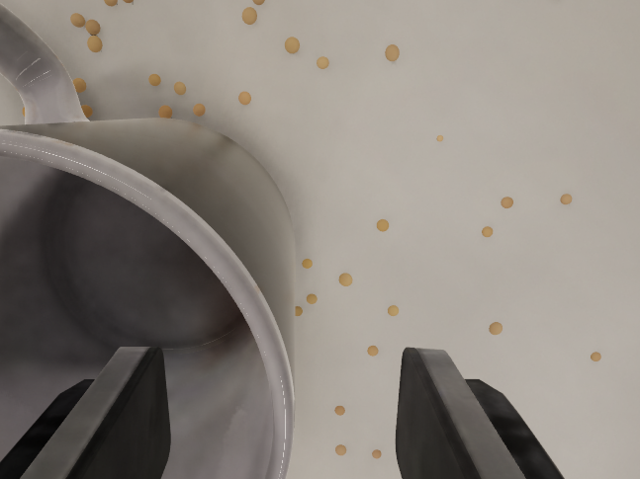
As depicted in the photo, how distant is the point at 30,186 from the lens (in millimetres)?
135

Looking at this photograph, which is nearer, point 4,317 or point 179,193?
point 179,193

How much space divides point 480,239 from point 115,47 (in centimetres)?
13.6

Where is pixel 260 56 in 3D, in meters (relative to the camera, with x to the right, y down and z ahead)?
(-0.019, -0.058, 0.159)

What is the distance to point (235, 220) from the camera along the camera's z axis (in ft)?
0.280

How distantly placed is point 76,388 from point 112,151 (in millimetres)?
36

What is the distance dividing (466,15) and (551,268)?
0.090m

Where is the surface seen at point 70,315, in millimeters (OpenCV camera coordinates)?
(-83, 25, 164)

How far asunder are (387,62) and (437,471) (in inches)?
5.13

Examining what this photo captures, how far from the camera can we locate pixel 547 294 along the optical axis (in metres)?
0.183

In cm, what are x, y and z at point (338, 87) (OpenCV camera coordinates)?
(0.6, -4.9, 16.2)

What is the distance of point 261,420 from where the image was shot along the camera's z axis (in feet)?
0.338

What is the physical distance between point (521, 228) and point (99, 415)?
153 millimetres

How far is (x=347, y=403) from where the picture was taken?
0.191 meters

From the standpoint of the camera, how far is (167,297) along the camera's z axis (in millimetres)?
169

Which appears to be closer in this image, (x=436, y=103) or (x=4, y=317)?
(x=4, y=317)

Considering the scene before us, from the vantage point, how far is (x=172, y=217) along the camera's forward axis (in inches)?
2.61

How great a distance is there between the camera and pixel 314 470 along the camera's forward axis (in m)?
0.199

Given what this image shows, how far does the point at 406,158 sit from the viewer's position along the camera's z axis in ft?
0.553

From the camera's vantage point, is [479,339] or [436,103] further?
[479,339]

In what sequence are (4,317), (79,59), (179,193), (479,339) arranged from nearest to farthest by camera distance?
(179,193), (4,317), (79,59), (479,339)

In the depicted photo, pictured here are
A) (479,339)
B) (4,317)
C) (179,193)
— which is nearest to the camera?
(179,193)

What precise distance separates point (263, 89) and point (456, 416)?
0.126m
